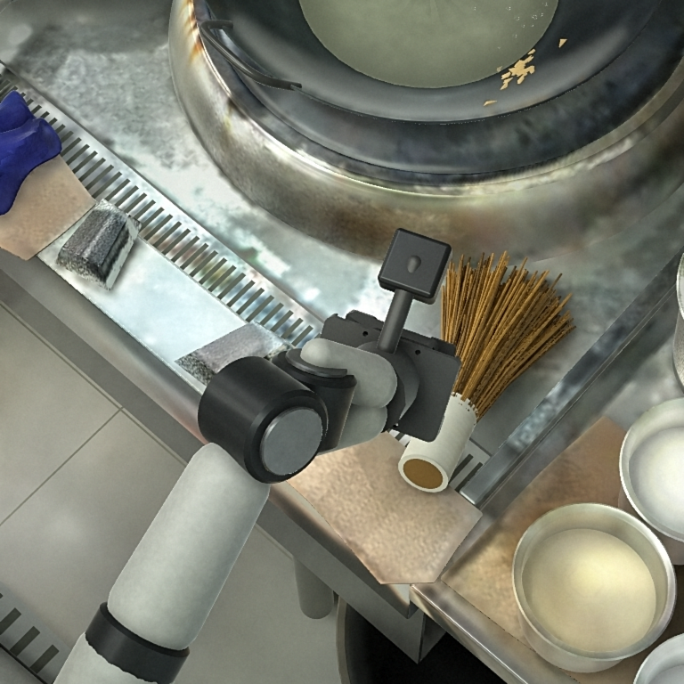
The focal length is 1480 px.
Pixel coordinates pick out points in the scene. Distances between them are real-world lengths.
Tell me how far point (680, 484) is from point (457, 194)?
1.134 ft

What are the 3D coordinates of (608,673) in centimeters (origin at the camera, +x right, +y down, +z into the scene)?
(21.7, 26.9, 120.1)

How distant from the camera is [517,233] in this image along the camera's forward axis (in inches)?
55.27

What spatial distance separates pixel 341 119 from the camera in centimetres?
137.1

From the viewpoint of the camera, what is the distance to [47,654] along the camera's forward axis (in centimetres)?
202.4

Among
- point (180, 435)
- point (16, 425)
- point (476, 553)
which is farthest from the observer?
point (16, 425)

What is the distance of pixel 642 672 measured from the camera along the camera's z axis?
1108mm

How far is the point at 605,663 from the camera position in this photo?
3.829ft

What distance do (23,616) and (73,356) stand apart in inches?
19.50

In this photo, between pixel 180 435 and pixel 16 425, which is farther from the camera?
pixel 16 425

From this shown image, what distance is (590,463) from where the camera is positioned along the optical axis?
128.1cm

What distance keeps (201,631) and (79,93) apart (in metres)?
0.828

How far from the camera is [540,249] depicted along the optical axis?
1.425 metres

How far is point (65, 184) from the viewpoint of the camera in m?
1.419

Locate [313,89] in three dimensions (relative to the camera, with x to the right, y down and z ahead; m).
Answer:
(-0.026, -0.225, 1.321)

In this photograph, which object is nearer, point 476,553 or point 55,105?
point 476,553

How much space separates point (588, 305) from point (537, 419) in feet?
0.550
